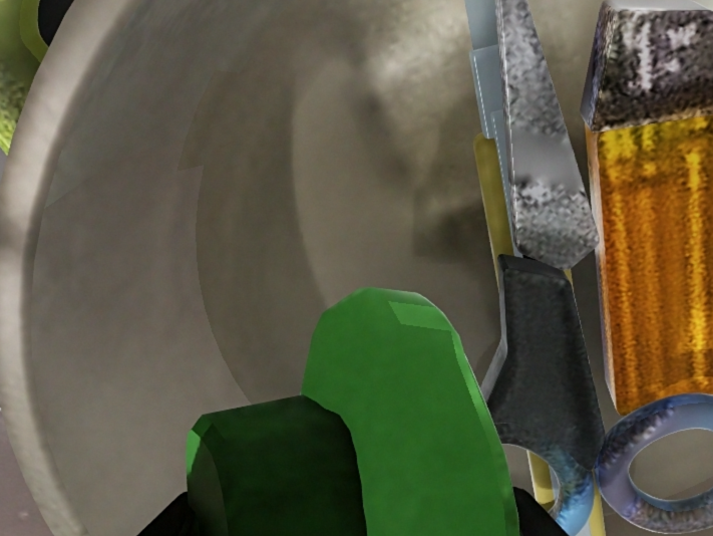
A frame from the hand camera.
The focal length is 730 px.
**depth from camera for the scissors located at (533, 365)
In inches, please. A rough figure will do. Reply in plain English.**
That's 5 in.

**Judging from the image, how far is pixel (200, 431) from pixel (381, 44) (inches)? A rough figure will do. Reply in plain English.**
Roughly 3 in in a straight line.

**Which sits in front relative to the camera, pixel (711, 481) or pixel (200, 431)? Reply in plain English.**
That's pixel (200, 431).

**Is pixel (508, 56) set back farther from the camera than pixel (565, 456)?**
no

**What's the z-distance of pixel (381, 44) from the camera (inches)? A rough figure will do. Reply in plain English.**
The camera is 5 in from pixel (381, 44).

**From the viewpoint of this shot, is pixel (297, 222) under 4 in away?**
no

